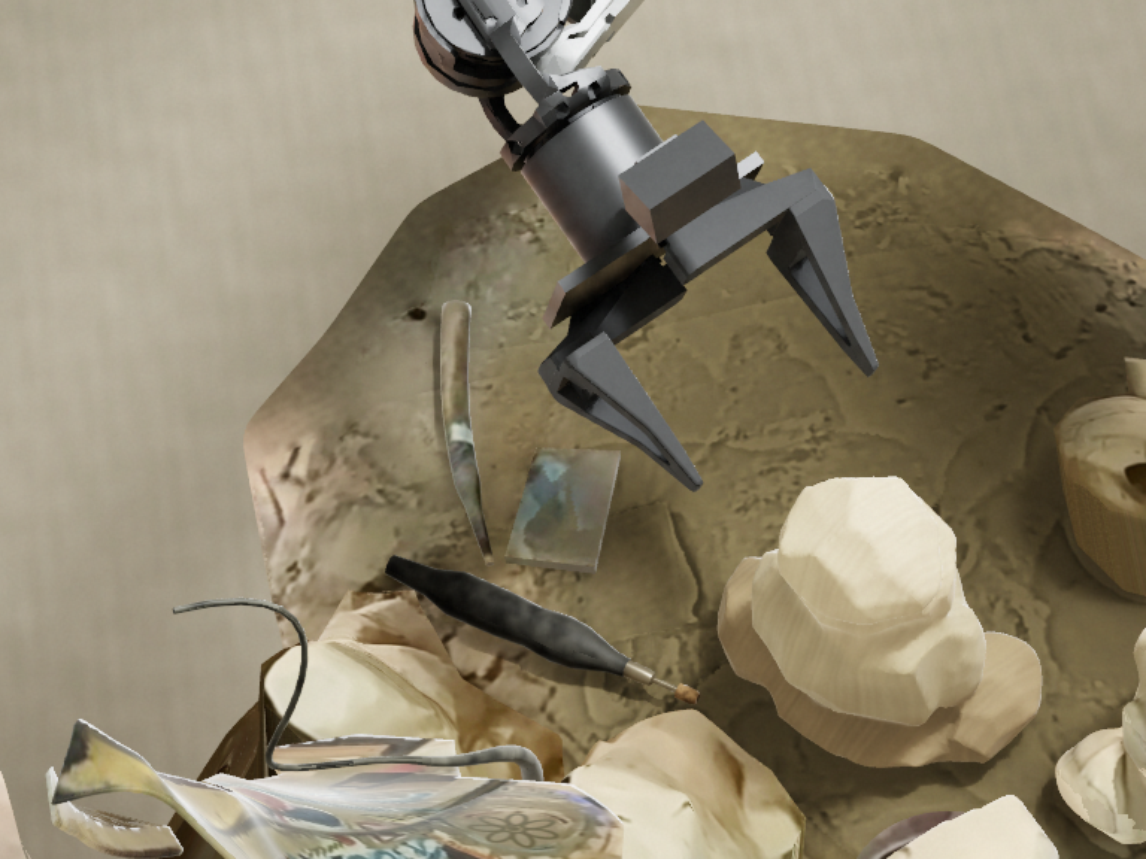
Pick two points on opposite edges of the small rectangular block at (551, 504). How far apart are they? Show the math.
True size ~ 4.2 cm
Endpoints: (521, 498), (606, 516)
Apparent size = sqrt((606 - 521)**2 + (516 - 498)**2) = 87 px
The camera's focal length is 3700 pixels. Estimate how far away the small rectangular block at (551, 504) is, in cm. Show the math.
Distance from the camera = focal length * true size / apparent size = 3700 * 4.2 / 87 = 178.6 cm
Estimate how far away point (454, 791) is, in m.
1.40
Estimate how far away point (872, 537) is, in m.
1.53
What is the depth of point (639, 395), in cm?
152.7
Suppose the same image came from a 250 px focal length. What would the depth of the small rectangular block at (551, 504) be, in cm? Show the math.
Distance from the camera = focal length * true size / apparent size = 250 * 4.2 / 87 = 12.1 cm
